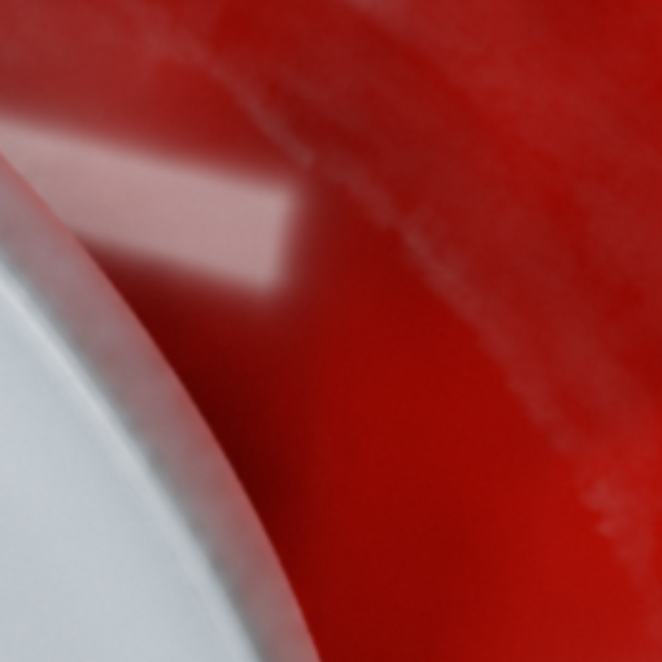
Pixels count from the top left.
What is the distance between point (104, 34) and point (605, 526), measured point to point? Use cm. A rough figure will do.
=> 6
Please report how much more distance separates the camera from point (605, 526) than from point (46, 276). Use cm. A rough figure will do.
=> 5
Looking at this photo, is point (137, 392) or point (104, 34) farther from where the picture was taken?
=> point (104, 34)
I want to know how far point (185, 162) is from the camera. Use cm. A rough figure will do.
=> 12
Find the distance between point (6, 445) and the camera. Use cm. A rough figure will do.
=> 10
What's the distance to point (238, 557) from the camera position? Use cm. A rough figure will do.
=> 8
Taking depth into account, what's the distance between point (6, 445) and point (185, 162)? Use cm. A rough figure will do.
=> 3
